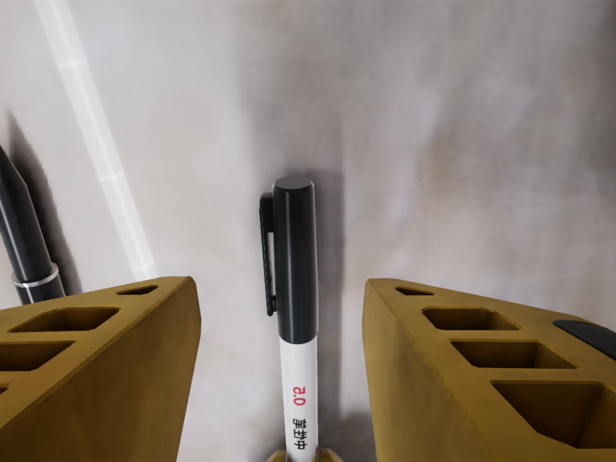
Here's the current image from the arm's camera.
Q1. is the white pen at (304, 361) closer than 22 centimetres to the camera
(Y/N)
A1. Y

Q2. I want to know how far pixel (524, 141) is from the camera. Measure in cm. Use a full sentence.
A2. Looking through the camera, pixel (524, 141) is about 10.2 centimetres away.

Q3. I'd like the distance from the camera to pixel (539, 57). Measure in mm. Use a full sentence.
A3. The estimated depth of pixel (539, 57) from the camera is 93 millimetres.

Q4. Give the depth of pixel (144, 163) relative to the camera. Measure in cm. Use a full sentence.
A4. The distance between the lens and pixel (144, 163) is 10.7 centimetres.

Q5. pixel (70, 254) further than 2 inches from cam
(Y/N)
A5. Y

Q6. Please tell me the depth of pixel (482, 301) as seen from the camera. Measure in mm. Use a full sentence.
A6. From where the picture was taken, pixel (482, 301) is about 66 millimetres away.

